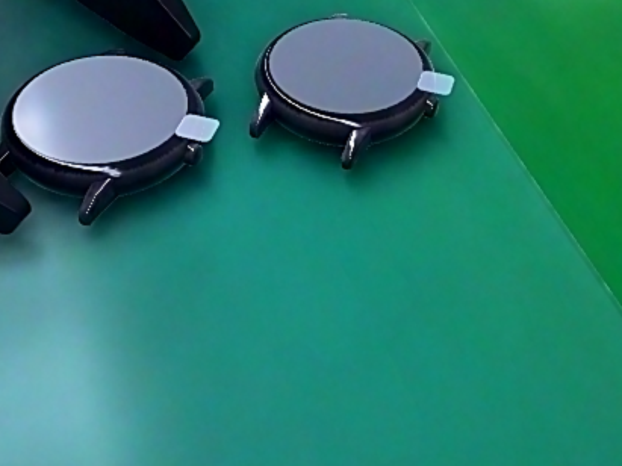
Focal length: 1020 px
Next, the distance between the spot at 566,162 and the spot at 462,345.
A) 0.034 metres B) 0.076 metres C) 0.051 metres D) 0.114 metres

B)

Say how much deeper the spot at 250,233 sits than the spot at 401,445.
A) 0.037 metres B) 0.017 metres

A)

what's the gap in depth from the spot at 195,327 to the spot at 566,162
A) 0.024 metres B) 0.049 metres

B)

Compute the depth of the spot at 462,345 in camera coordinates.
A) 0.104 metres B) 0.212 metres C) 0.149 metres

B)

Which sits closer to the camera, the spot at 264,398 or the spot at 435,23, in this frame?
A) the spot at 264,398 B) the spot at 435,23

A)

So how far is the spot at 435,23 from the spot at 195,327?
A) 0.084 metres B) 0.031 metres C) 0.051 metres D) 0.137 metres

D)

